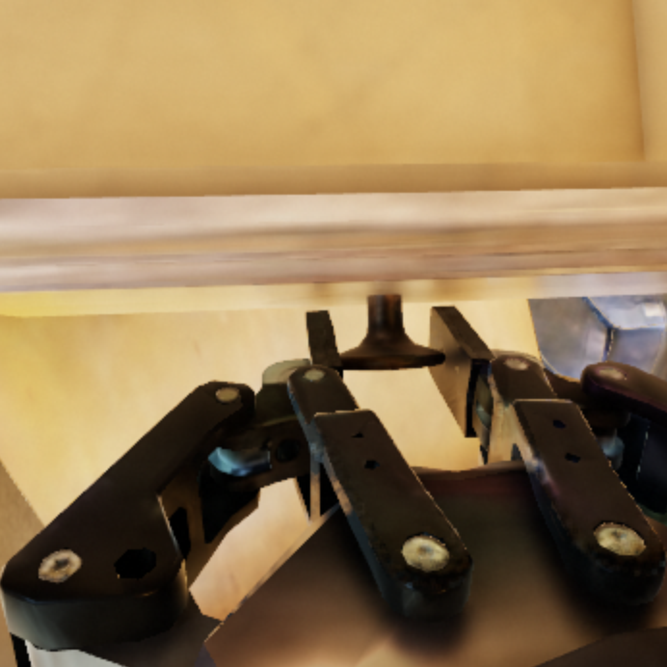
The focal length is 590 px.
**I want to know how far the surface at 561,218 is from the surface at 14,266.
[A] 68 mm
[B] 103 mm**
B

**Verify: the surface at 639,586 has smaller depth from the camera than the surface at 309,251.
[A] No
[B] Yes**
B

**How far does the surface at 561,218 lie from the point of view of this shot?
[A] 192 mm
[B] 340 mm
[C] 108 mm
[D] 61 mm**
C

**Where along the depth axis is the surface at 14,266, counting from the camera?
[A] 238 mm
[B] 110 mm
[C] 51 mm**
B

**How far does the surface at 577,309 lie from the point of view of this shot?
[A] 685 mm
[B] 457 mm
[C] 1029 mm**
A

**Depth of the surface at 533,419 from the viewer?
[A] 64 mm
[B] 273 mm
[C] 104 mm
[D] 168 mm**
C

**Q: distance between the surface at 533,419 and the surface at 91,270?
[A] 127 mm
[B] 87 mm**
B

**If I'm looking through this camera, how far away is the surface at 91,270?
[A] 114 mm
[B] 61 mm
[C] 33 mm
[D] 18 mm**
A

